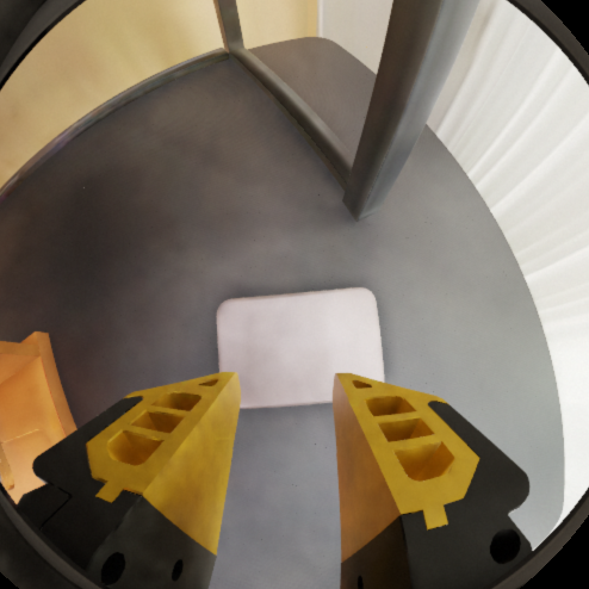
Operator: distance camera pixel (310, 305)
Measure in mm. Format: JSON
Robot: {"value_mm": 143}
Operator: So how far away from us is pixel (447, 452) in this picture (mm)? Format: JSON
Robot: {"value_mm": 41}
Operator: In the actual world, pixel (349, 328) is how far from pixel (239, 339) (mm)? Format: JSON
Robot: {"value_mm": 59}
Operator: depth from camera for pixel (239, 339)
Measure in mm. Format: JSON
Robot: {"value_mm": 139}
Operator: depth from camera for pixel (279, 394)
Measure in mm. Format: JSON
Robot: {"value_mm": 134}
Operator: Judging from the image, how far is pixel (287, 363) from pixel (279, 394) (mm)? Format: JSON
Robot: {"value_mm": 17}
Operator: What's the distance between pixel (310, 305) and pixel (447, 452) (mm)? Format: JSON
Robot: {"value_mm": 107}
